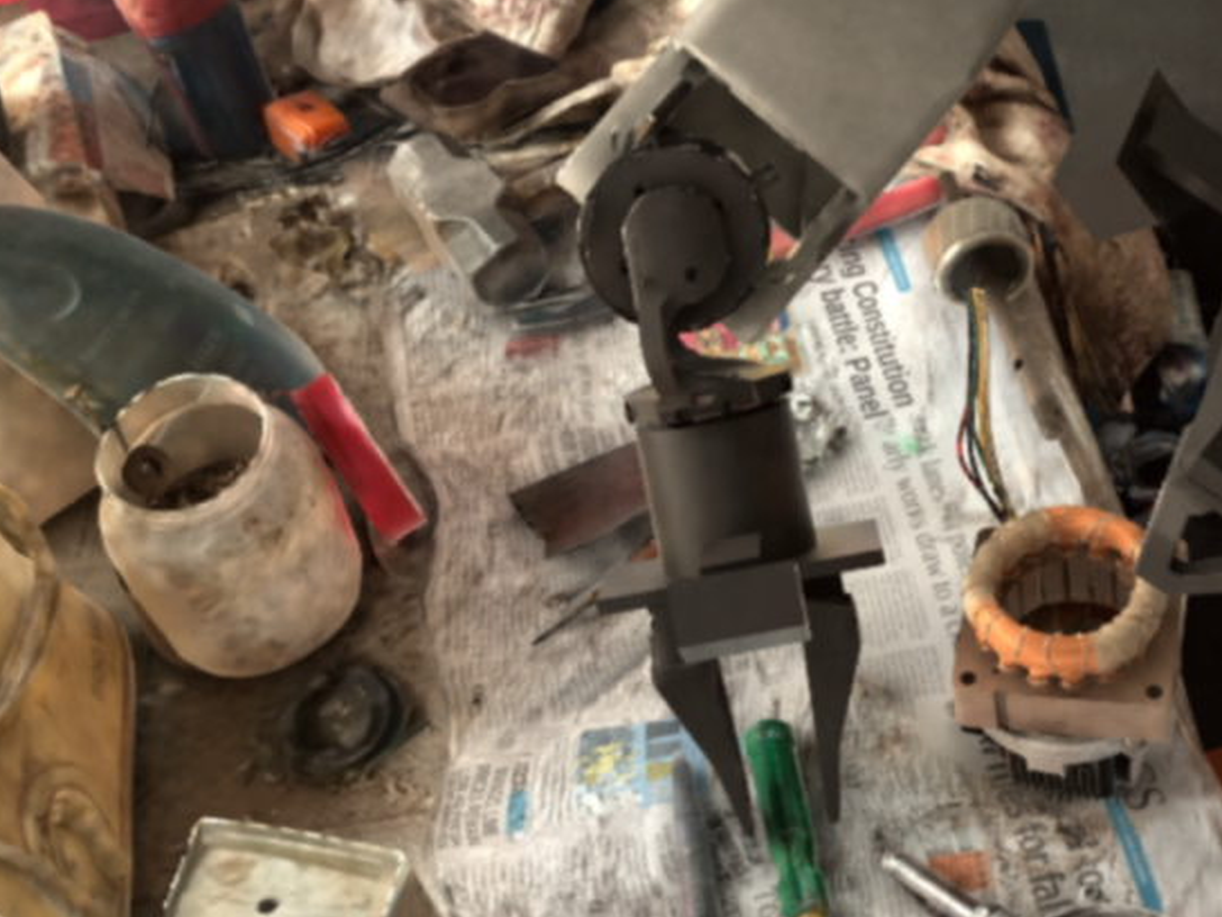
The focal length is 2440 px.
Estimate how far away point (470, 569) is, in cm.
103.6
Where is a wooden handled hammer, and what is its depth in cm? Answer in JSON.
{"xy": [434, 187], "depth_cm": 115.2}
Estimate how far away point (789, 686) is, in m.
0.96
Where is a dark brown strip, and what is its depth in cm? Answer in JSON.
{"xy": [562, 524], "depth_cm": 102.6}
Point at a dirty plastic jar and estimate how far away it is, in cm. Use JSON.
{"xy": [239, 459], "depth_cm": 104.3}
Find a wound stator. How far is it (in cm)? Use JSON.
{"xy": [1142, 657], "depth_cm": 83.3}
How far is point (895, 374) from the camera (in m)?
1.06
